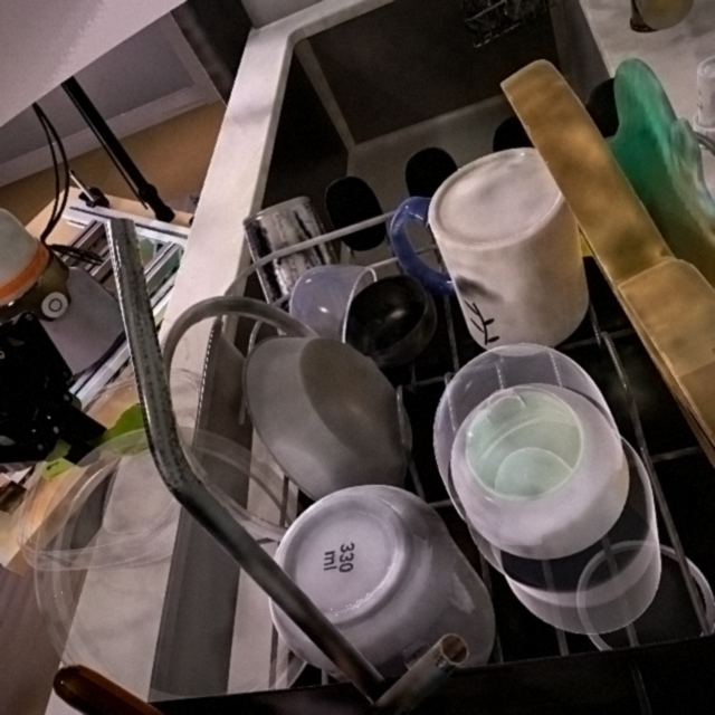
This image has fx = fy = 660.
- Which object, the drinking straw at (x=421, y=687) or the white mug at (x=515, y=277), has more distance to the camera? Answer in a sentence.
- Looking at the drinking straw at (x=421, y=687) and the white mug at (x=515, y=277), the one further back is the white mug.
- What's the camera depth reading for the bent straw at (x=140, y=312)? Answer in a sentence.
- The bent straw at (x=140, y=312) lies at roughly 0.180m from the camera.
- I need to know which is nearer the camera, pixel (x=161, y=248) or pixel (x=597, y=329). Answer in a sentence.
- Weighing pixel (x=161, y=248) against pixel (x=597, y=329) for camera distance, the nearer is pixel (x=597, y=329).
- depth from camera for pixel (x=288, y=16)
Answer in a sentence.
- From the lens, pixel (x=288, y=16) is about 1.095m away.
- Measure the straight-line distance from the white mug at (x=515, y=277) to the bent straw at (x=140, y=312). Answer in a sentence.
- distance from the white mug at (x=515, y=277) to the bent straw at (x=140, y=312) is roughly 0.234m
- What's the depth of pixel (x=609, y=47) in this frame? Answer in a sentence.
- The z-distance from the camera to pixel (x=609, y=47) is 0.683m.
- How far is pixel (x=385, y=412) from where the picture was taken? Answer in a sentence.
- Measured from the camera, pixel (x=385, y=412) is 0.389m away.
